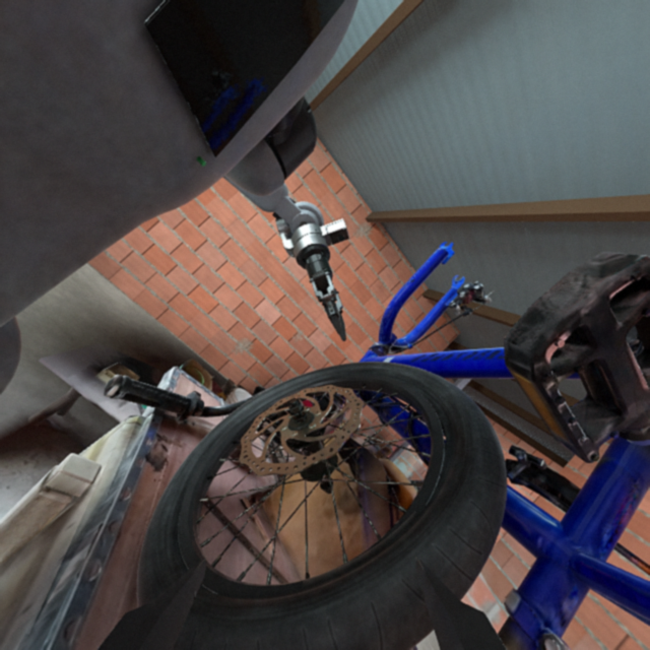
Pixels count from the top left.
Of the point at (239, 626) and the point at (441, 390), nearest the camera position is the point at (239, 626).
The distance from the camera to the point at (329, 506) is 43.8 cm.
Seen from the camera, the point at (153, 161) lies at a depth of 13.5 cm.
